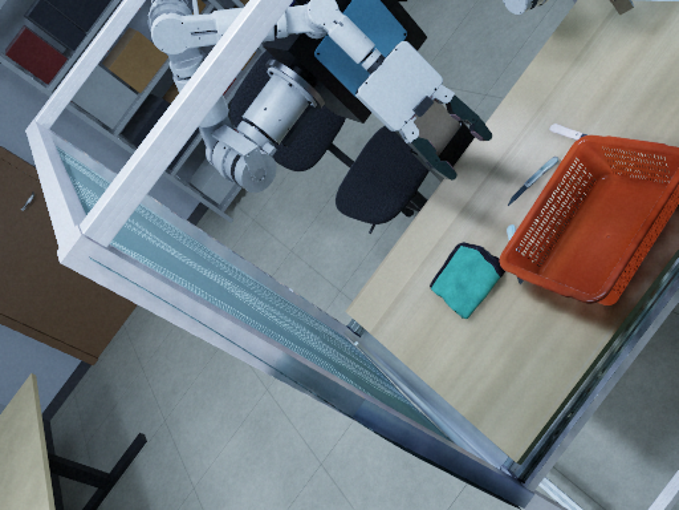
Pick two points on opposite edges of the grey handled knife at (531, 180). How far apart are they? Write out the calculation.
Actual size: about 15.4 cm
Edges: (509, 200), (558, 157)
Size in pixels = sqrt((558 - 509)^2 + (200 - 157)^2) = 65 px
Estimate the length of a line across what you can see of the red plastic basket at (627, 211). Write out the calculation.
Actual size: about 35.8 cm
Edges: (550, 290), (645, 141)
Size in pixels = sqrt((645 - 550)^2 + (290 - 141)^2) = 177 px
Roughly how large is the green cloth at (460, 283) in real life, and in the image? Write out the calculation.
Actual size: about 16.0 cm
Edges: (445, 303), (486, 251)
Size in pixels = sqrt((486 - 445)^2 + (303 - 251)^2) = 66 px
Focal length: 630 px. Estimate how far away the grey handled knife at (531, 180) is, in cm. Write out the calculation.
Depth = focal length * actual size / size in pixels = 630 * 15.4 / 65 = 149.3 cm
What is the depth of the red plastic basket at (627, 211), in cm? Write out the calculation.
Depth = focal length * actual size / size in pixels = 630 * 35.8 / 177 = 127.4 cm
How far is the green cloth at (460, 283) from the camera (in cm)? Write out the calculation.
Depth = focal length * actual size / size in pixels = 630 * 16.0 / 66 = 152.7 cm
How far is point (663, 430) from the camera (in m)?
1.781
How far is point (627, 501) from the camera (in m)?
1.752
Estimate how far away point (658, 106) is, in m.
1.414
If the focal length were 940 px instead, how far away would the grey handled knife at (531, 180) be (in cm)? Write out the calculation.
Depth = focal length * actual size / size in pixels = 940 * 15.4 / 65 = 222.7 cm
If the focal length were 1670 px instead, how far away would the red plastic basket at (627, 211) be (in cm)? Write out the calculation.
Depth = focal length * actual size / size in pixels = 1670 * 35.8 / 177 = 337.8 cm
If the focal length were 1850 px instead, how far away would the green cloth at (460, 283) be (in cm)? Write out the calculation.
Depth = focal length * actual size / size in pixels = 1850 * 16.0 / 66 = 448.5 cm
